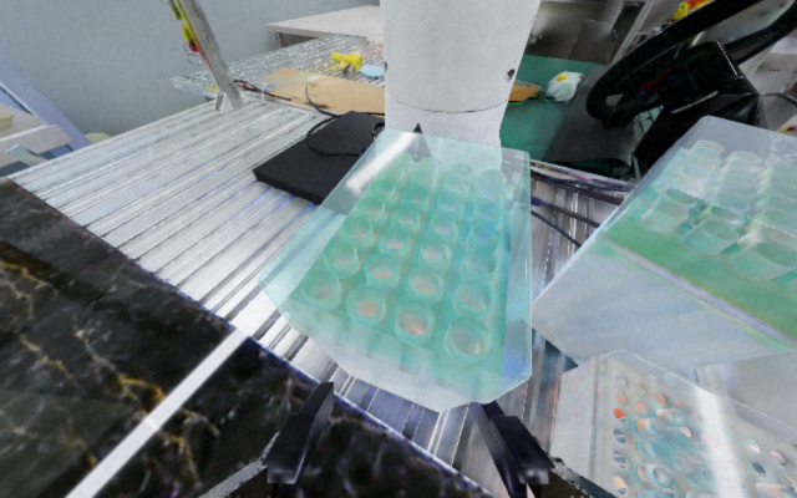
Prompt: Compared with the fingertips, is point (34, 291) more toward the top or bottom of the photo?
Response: top

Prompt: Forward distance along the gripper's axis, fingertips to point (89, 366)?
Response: around 6.2 centimetres

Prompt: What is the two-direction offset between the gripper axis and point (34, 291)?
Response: left by 39.0 centimetres and up by 5.2 centimetres

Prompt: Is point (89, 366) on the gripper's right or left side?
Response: left

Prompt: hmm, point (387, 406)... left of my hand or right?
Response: left

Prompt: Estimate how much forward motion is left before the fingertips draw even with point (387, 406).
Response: around 4.7 centimetres

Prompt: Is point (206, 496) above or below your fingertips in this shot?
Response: below

